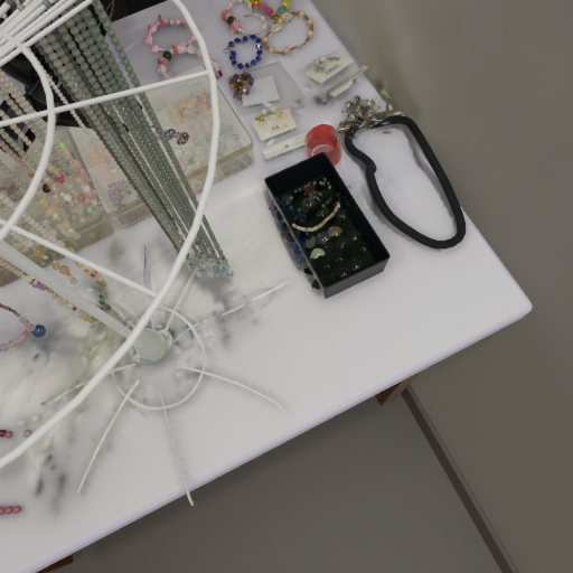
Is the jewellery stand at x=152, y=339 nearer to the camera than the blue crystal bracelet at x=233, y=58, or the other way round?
The jewellery stand.
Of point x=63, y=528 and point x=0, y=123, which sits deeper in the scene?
Point x=63, y=528.
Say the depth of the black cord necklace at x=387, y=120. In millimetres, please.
525 millimeters.
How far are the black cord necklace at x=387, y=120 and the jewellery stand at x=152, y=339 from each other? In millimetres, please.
349 millimeters.
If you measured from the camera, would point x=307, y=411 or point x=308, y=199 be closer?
Point x=307, y=411.
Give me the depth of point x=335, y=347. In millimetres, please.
452 millimeters.
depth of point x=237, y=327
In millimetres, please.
468 millimeters.
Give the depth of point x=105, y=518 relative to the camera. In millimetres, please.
413 millimeters.
